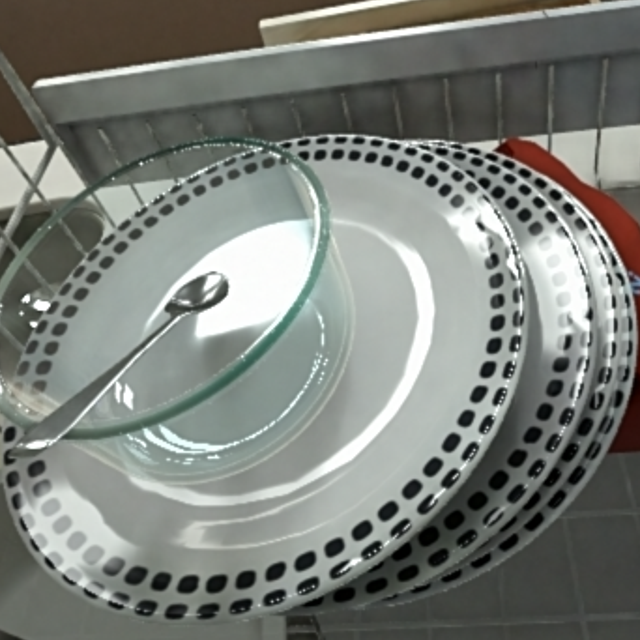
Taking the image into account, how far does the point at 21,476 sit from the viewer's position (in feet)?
1.06

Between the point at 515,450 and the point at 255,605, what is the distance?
4.45 inches

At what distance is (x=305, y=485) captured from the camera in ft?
0.94

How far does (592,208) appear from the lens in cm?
34.6

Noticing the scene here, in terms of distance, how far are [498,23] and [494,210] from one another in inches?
5.82

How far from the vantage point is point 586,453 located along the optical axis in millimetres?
267

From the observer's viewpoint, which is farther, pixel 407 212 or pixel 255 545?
pixel 407 212

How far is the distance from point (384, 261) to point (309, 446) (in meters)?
0.10

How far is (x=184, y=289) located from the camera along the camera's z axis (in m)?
0.36

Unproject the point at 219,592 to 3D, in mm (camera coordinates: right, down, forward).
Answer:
(-35, 97, 262)

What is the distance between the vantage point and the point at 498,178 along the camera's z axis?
350mm

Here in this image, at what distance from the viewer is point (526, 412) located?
27.8 cm

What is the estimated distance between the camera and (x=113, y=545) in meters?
0.29

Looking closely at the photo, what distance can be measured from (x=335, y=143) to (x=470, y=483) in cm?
21.3

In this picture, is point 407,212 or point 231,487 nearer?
point 231,487

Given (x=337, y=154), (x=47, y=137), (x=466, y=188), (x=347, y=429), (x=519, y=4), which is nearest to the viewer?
(x=347, y=429)

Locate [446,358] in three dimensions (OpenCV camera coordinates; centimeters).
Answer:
(5.7, 1.6, 29.2)

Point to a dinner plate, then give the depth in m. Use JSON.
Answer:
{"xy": [498, 554], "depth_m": 0.259}

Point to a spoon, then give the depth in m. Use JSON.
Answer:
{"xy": [201, 292], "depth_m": 0.354}
